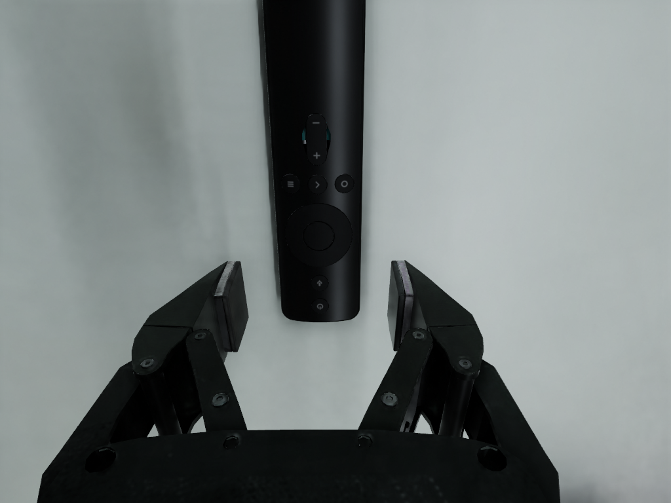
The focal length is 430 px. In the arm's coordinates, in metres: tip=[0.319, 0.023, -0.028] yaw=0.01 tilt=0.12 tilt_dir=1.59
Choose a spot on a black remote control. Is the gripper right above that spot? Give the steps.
Black remote control: at (311, 122)
Going straight down, the gripper lands at: (318, 266)
Error right in the picture ~ -0.001 m
Error up in the picture ~ 0.061 m
Picture right, in the arm's axes = (cos(yaw), sin(yaw)) = (cos(0.01), sin(0.01)) = (1.000, 0.010)
Picture up, in the arm's axes = (-sin(yaw), cos(yaw)) = (-0.010, 1.000)
Move = error right * picture right + error up * picture up = -0.001 * (1.000, 0.010) + 0.061 * (-0.010, 1.000) = (-0.002, 0.061) m
Goal = tip + move = (0.319, 0.023) + (-0.002, 0.061) = (0.317, 0.084) m
Distance to move = sqrt((-0.002)**2 + 0.061**2) = 0.061 m
Lined up (within 0.02 m)? 0.061 >= 0.02, so no
